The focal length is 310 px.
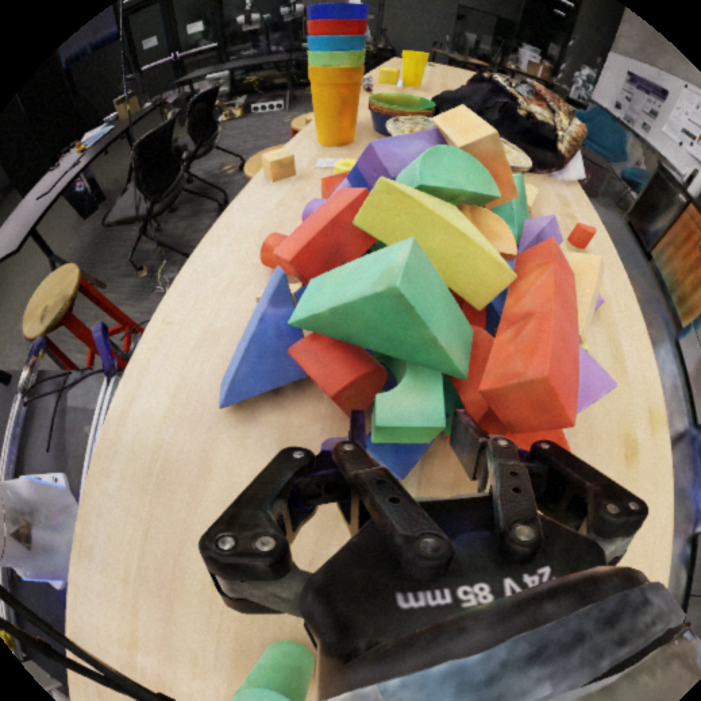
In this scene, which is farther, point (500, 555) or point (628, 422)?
point (628, 422)

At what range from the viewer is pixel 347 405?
0.591 ft

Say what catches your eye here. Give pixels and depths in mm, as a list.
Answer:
- green triangle block [396,299]: 128 mm
- red cup [347,24]: 264 mm
- orange block [276,170]: 380 mm

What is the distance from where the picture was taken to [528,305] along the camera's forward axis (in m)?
0.155

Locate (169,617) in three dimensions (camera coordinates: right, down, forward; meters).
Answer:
(-0.142, 0.196, 0.143)

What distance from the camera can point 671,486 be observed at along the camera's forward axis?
7.03 inches

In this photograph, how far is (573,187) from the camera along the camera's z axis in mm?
457

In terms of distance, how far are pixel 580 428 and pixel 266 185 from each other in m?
0.477

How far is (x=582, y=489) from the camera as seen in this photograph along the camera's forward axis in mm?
81

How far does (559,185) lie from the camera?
1.471 feet

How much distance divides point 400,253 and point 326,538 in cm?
18.2

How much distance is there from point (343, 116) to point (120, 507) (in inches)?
22.73

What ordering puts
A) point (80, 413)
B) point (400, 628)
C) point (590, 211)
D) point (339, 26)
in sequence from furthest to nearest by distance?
1. point (590, 211)
2. point (80, 413)
3. point (339, 26)
4. point (400, 628)

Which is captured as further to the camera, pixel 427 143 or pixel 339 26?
pixel 339 26

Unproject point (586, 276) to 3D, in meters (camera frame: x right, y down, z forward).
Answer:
(0.184, -0.063, 0.190)

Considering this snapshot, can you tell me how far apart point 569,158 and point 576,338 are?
0.564m

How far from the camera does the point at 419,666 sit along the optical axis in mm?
23

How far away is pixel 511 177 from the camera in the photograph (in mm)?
213
